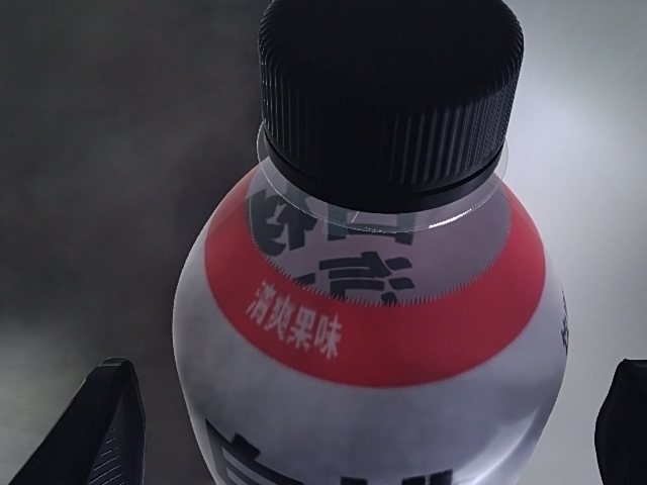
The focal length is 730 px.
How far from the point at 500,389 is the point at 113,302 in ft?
0.25

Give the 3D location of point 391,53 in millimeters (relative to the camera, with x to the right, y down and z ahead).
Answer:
(7, -21, 79)

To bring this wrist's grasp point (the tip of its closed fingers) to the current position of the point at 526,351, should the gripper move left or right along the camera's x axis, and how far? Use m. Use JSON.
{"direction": "right", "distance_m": 0.020}

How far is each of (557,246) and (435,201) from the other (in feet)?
0.50

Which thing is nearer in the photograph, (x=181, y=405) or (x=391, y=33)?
(x=391, y=33)

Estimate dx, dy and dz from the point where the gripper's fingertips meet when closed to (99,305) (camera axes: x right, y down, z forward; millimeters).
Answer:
(-52, -14, 8)

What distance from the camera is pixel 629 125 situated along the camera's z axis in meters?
0.20

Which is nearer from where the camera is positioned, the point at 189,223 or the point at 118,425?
the point at 118,425

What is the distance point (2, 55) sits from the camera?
0.10 m

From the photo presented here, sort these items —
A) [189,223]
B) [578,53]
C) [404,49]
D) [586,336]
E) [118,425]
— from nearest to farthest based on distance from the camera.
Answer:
[404,49] < [118,425] < [189,223] < [578,53] < [586,336]

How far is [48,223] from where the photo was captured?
12.1cm

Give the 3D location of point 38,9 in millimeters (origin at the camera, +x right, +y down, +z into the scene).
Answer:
(-38, -31, 97)

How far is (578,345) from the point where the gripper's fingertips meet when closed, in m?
0.19

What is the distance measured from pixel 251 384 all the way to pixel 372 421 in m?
0.02

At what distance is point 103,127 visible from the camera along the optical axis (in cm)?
11.4

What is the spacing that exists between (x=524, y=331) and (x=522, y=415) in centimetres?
1.3

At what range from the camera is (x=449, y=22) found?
84mm

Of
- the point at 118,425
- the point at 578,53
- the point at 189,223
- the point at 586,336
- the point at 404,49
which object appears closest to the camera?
the point at 404,49

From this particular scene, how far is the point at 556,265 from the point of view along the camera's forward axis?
0.23m

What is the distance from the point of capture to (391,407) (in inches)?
3.76

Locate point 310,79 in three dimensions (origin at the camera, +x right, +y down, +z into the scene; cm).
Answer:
(-0.1, -1.7, 7.7)

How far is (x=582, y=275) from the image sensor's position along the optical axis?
25.1cm

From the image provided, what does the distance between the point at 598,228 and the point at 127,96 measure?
17.0 centimetres

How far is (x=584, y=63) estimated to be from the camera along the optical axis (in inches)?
6.70

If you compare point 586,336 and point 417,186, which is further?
point 586,336

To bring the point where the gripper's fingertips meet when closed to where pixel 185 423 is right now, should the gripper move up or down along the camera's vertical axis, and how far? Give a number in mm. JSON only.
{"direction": "down", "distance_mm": 19}

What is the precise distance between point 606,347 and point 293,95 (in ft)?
0.90
